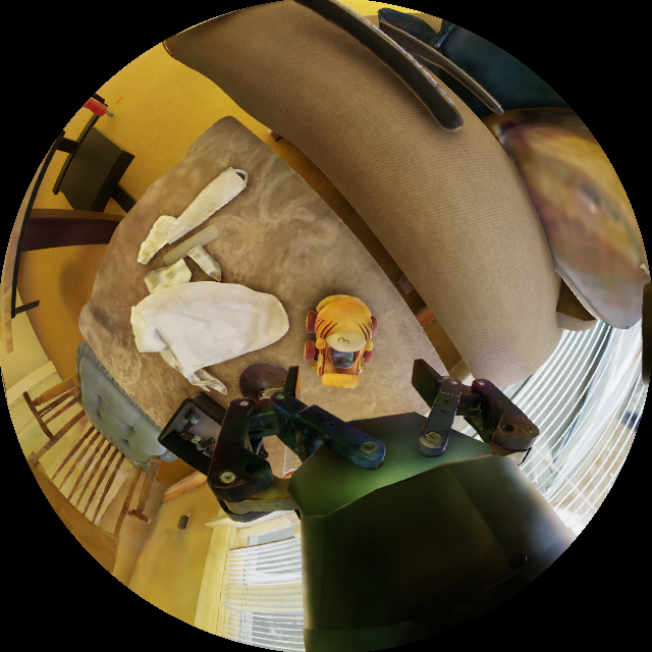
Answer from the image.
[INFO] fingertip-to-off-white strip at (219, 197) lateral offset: 16.5 cm left.
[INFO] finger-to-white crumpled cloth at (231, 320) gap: 18.5 cm.
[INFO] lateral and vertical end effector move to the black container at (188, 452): 29.6 cm left / 26.5 cm down.
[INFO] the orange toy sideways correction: 0.5 cm left.
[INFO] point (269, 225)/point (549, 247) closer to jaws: Point (269, 225).
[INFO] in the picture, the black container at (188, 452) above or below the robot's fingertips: Below.
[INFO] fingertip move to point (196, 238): 20.2 cm left / 12.6 cm up / 14.9 cm forward.
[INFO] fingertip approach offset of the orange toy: 9.5 cm.
